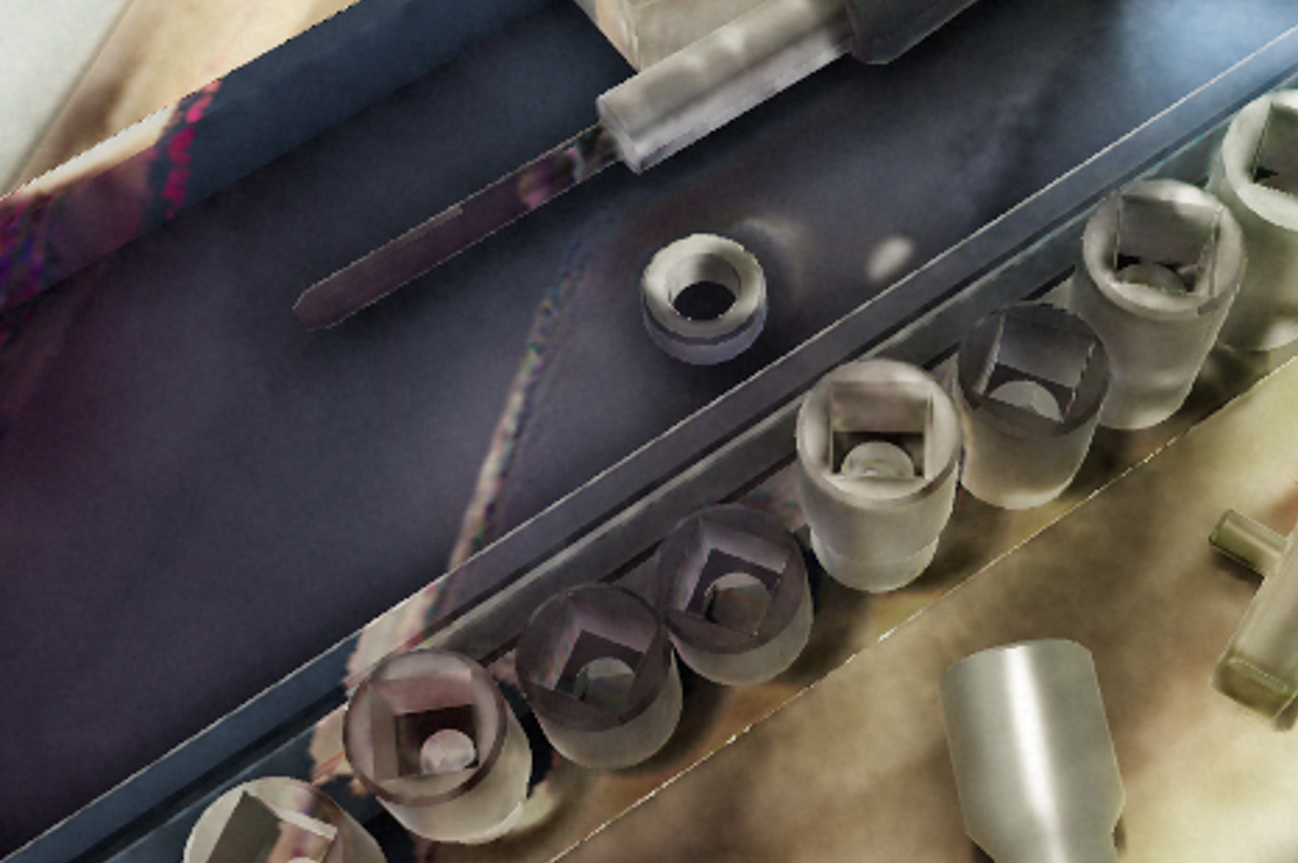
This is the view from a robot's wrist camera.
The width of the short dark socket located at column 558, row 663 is 2 cm.
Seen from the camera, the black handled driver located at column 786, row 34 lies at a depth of 29 cm.
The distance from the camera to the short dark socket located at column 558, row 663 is 25 cm.
